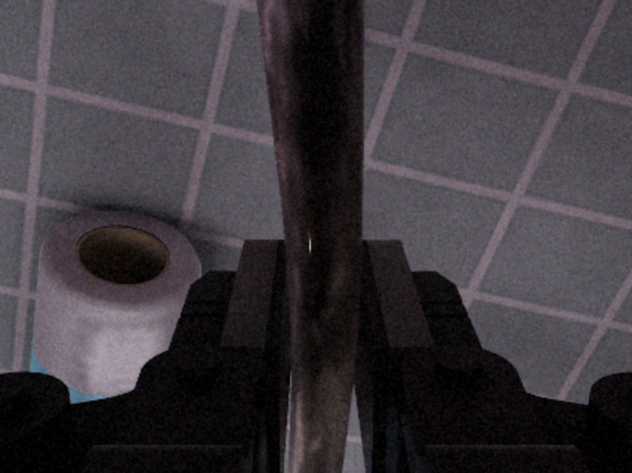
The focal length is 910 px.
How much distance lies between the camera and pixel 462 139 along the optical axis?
261mm

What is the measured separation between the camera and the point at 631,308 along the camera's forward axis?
297mm

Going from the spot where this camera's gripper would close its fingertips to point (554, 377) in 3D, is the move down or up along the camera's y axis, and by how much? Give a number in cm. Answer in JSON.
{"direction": "down", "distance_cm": 3.7}

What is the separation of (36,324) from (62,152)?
0.166 feet

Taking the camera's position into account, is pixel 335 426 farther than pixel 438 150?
No

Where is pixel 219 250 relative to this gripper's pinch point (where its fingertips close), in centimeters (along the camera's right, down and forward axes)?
(-3.1, -0.8, 15.4)

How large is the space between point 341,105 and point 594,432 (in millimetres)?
46

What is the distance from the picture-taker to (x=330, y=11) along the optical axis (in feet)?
0.33

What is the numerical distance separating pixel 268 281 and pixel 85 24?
15.0 centimetres

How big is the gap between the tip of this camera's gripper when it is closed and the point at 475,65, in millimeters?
136

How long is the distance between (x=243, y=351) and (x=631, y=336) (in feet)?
0.77

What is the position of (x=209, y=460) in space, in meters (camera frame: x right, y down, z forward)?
(-0.008, 0.017, 0.070)

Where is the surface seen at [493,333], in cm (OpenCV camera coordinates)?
(6.0, 3.3, 30.5)

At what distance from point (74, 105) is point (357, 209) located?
0.16m

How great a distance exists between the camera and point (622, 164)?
265mm

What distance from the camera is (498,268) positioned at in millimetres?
289

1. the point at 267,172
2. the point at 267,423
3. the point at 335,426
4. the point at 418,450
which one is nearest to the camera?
the point at 418,450

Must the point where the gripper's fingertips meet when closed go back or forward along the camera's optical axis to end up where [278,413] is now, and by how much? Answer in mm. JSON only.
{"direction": "back", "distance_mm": 29}

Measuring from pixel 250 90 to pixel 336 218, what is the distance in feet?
0.48

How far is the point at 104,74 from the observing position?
0.822 feet

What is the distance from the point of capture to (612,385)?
9.1 centimetres

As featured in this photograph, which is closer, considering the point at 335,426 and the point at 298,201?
the point at 298,201

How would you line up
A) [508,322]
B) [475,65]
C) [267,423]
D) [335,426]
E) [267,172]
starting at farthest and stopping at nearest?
1. [508,322]
2. [267,172]
3. [475,65]
4. [335,426]
5. [267,423]

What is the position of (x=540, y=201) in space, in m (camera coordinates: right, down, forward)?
(0.068, -0.010, 0.273)

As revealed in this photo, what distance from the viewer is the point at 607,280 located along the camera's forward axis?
29.1 centimetres

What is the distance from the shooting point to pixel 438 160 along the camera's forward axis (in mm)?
265

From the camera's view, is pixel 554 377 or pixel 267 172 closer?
pixel 267 172
